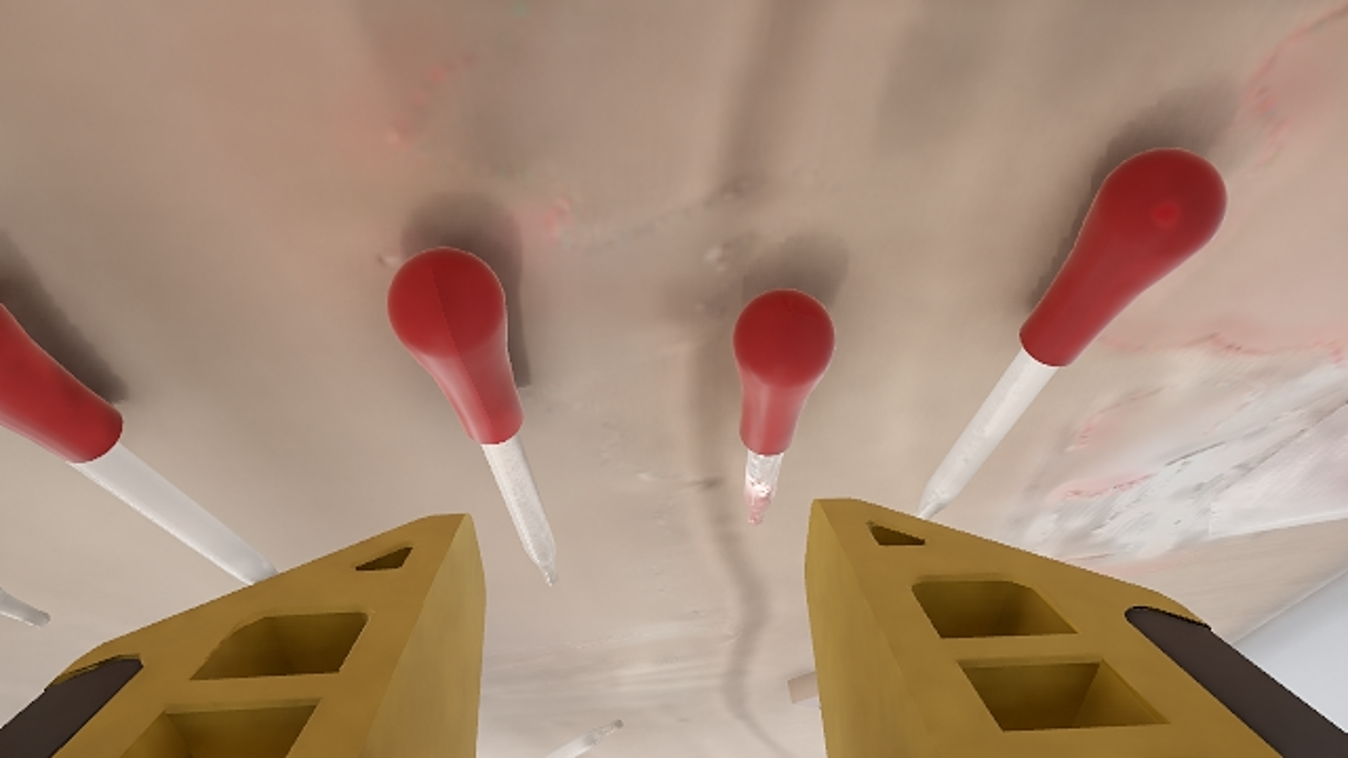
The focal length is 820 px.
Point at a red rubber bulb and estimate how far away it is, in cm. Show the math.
Position in the image: (769, 329)
Edge pixels: (737, 372), (825, 372)
Size in the image = 825 − 737 = 88 px
Actual size ≈ 1.3 cm
Depth = focal length × actual size / size in the image = 820 × 1.3 / 88 = 12.1 cm
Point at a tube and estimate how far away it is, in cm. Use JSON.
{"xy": [1001, 411], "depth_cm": 15.2}
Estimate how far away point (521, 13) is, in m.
0.087
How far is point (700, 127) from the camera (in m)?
0.102
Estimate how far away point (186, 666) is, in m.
0.062
